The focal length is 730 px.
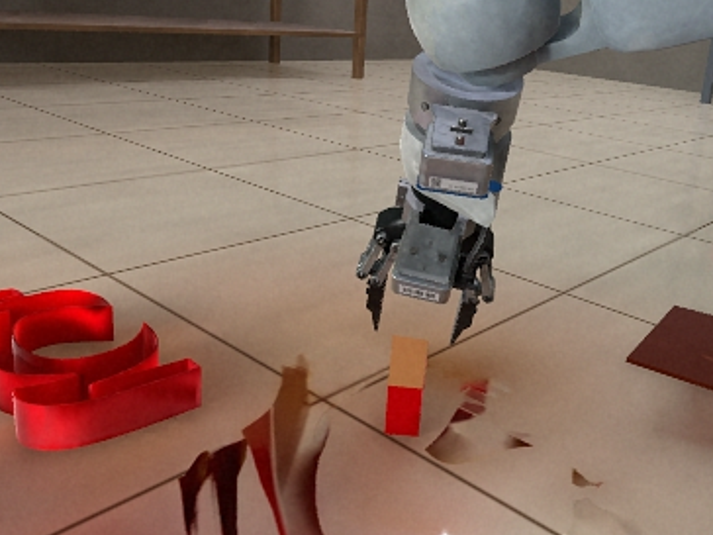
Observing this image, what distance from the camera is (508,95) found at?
0.452 metres

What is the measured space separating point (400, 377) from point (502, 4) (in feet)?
1.147

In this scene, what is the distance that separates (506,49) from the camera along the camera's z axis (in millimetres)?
410

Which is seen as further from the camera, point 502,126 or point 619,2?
point 502,126

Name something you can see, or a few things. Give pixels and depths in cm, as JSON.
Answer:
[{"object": "red tan rectangular block", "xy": [398, 422], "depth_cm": 64.1}, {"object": "red letter shell", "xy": [83, 389], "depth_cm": 65.6}]

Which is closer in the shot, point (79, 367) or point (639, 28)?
point (639, 28)

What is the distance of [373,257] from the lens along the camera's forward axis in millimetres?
564

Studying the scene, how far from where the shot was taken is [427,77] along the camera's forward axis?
459mm

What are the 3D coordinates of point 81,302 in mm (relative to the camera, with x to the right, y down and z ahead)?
(-285, 34, 816)

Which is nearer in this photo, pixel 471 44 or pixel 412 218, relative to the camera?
pixel 471 44

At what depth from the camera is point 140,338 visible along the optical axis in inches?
28.48

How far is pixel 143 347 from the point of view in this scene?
2.430ft

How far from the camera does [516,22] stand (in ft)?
1.311

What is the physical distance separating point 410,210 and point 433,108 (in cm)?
8.9

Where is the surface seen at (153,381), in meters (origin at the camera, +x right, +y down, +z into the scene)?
(-0.171, 0.096, 0.667)

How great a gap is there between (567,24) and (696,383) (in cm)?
46.4

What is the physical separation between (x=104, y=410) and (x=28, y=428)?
0.180ft

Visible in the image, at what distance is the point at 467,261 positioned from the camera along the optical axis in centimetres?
48.7
